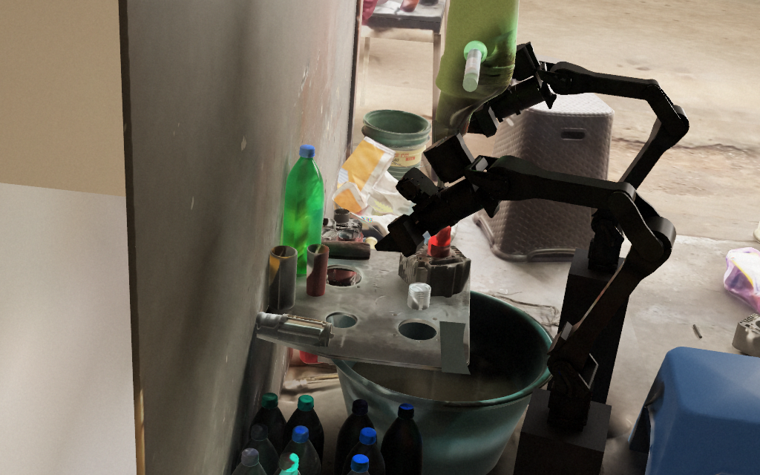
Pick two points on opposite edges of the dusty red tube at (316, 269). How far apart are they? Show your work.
True size ≈ 10.8 cm
Edge pixels: (314, 296), (318, 244)
Size in pixels = √((318 − 314)² + (296 − 244)²) = 52 px
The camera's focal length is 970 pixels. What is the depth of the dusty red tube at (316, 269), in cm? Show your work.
Depth = focal length × true size ÷ size in pixels = 970 × 10.8 ÷ 52 = 201.5 cm
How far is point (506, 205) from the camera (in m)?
2.995
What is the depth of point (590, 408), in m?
1.708
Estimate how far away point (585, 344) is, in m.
1.584
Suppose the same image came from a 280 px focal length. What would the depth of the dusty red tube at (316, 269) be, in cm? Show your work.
Depth = focal length × true size ÷ size in pixels = 280 × 10.8 ÷ 52 = 58.2 cm
